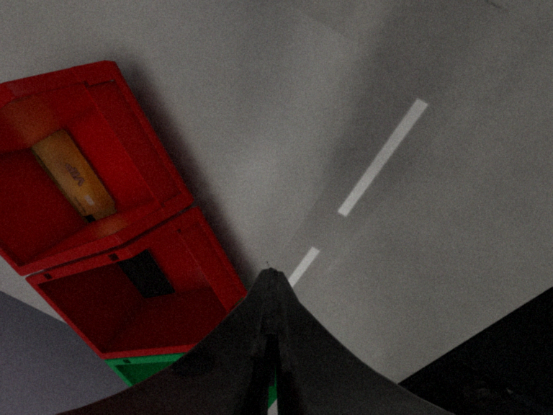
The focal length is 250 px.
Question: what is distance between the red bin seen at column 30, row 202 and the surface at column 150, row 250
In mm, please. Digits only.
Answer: 121

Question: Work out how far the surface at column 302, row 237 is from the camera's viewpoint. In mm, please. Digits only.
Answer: 247

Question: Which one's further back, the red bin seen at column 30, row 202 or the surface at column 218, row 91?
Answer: red bin seen at column 30, row 202

